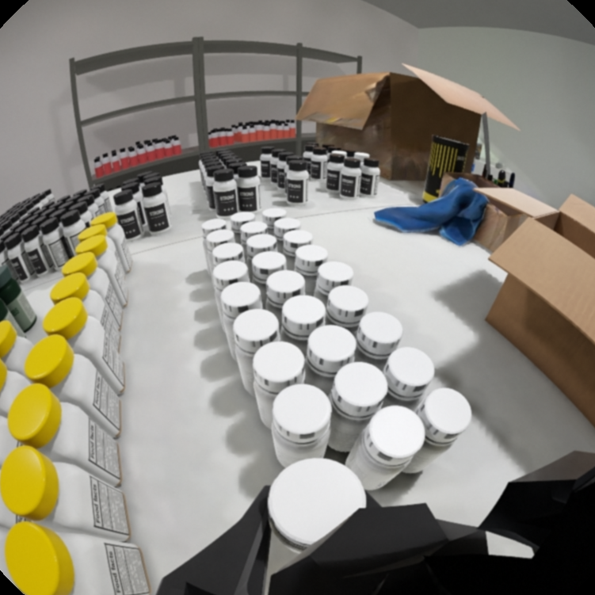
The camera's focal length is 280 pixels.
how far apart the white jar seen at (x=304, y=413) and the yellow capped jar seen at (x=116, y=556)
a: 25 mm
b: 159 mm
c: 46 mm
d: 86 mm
b
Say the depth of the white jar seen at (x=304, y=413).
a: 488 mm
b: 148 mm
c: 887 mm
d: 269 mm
b
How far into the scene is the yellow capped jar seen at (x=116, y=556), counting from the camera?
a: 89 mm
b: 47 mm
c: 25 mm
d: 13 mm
a
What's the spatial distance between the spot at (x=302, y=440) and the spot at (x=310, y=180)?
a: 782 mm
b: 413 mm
a
